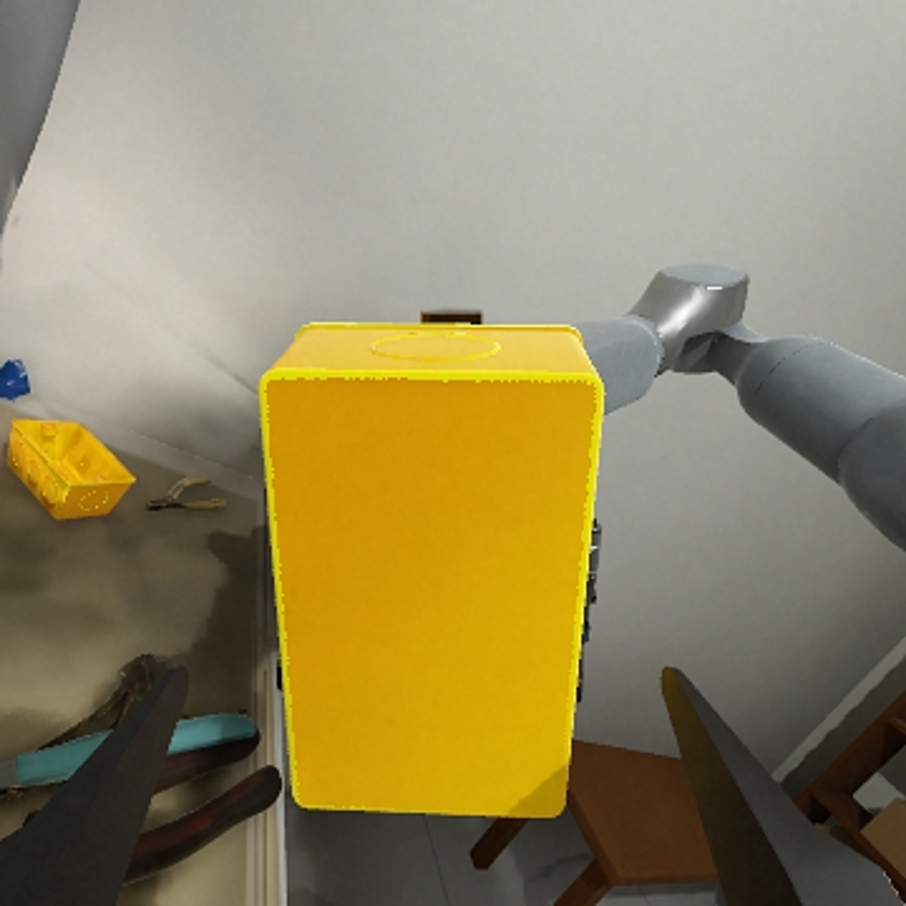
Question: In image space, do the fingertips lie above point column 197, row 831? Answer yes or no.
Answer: Yes

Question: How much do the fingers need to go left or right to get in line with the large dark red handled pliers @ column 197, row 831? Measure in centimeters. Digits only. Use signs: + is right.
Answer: -13.9

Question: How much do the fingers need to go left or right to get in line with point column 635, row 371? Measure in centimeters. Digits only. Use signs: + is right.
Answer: 18.5

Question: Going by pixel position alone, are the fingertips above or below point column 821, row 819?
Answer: Above

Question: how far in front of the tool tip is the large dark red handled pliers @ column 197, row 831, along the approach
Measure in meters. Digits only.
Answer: 0.056

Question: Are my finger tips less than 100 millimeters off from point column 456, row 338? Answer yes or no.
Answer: Yes

